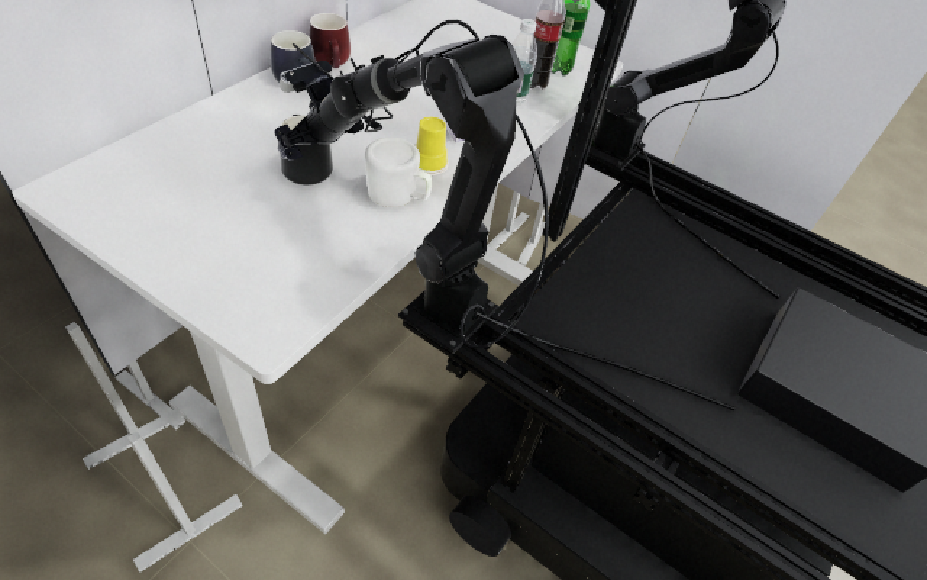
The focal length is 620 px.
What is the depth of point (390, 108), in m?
1.297
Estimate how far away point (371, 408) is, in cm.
166.8
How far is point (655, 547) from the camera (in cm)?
122.0
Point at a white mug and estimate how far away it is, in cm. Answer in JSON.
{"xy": [391, 187], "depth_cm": 104.8}
